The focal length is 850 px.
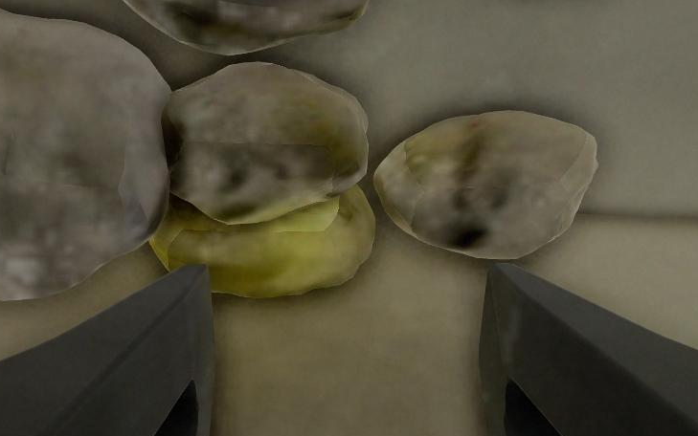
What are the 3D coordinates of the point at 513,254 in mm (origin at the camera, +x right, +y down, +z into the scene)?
(21, 5, 112)

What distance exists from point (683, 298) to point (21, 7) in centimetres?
9.4

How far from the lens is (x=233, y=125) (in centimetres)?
9.4

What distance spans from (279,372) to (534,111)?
0.047 m

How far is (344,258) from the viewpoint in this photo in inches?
4.33

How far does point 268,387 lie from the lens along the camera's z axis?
108mm

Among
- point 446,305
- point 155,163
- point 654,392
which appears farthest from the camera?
point 446,305

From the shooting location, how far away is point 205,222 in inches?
4.18

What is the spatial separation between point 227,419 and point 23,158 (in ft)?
0.135

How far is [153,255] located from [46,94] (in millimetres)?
36

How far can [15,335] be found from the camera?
0.356ft

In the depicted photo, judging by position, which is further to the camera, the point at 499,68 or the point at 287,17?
the point at 499,68

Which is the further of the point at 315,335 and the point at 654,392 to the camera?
the point at 315,335

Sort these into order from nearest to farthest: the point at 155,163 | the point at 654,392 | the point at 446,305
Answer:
the point at 654,392 → the point at 155,163 → the point at 446,305

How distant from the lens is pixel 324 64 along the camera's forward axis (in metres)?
0.103

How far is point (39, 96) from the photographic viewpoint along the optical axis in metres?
0.086

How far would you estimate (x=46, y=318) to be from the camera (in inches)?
4.34

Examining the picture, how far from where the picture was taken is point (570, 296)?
81 millimetres

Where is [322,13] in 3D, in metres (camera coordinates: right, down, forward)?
(-0.002, -0.017, 0.070)

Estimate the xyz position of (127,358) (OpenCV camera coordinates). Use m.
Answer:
(-0.016, 0.010, 0.062)

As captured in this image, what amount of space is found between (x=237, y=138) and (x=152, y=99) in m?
0.011

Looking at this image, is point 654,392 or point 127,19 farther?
point 127,19
